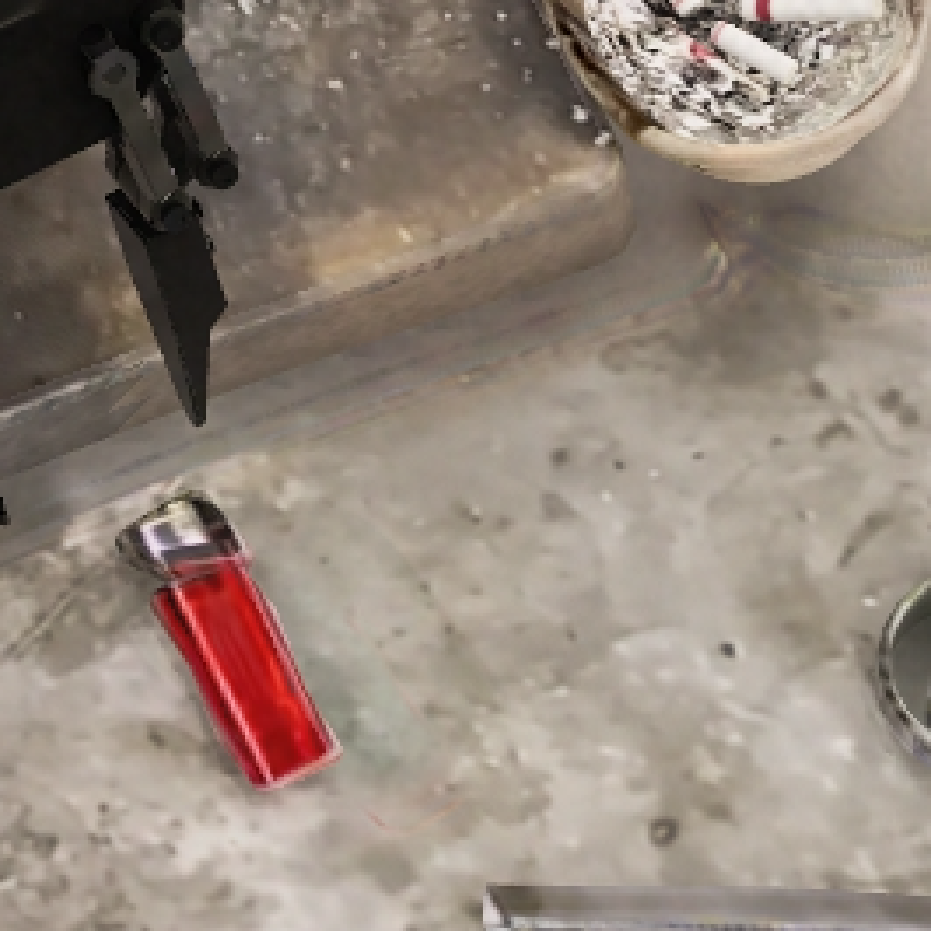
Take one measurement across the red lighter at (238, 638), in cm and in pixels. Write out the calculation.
Actual span ≈ 2.3 cm
Endpoints: (189, 666), (279, 616)
Apparent span = sqrt((279 - 189)^2 + (666 - 616)^2) = 103 px
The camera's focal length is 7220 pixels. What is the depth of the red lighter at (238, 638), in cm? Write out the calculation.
Depth = focal length * actual span / apparent span = 7220 * 2.3 / 103 = 161.2 cm
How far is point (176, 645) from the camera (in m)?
1.600
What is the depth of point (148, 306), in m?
1.537
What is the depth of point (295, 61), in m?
1.648
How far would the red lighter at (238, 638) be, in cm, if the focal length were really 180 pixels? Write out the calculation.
Depth = focal length * actual span / apparent span = 180 * 2.3 / 103 = 4.0 cm
